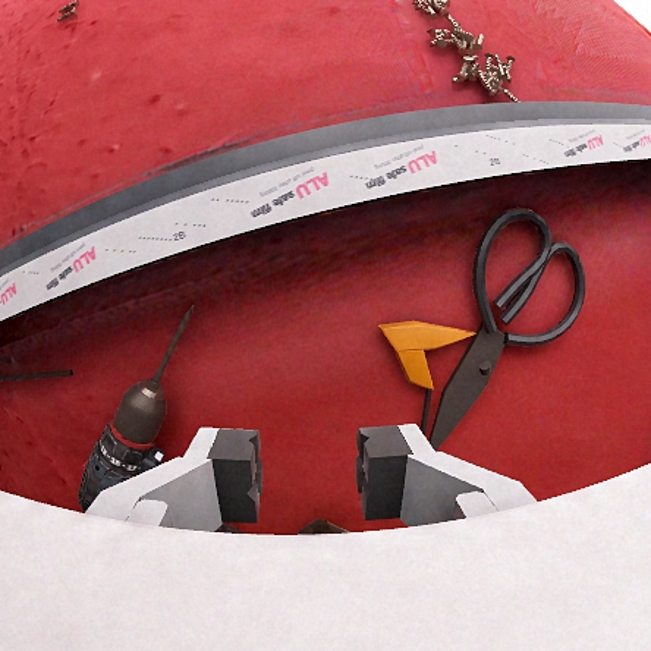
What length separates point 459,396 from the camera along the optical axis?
10.98 inches

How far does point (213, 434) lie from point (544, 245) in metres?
0.281

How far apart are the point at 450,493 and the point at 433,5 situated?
34.2 centimetres

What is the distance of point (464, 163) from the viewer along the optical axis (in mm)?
192

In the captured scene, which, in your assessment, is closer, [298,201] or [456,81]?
[298,201]

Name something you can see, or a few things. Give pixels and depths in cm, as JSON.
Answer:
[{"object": "dark grey scissors", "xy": [472, 362], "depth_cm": 27.4}]

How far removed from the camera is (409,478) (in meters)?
0.072

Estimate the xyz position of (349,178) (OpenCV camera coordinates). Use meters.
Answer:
(0.013, -0.081, 0.190)

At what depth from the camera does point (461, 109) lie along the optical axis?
19.1 centimetres

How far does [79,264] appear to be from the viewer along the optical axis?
0.620 ft

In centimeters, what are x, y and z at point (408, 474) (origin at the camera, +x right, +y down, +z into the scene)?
(1.7, 3.2, 7.2)

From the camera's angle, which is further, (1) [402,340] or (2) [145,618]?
(1) [402,340]

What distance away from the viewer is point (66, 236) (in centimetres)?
18.8

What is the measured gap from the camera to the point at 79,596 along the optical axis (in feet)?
0.079

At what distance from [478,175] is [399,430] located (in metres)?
0.175

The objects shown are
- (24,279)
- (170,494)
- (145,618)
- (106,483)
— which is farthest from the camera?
(106,483)

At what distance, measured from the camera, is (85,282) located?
19.1 centimetres
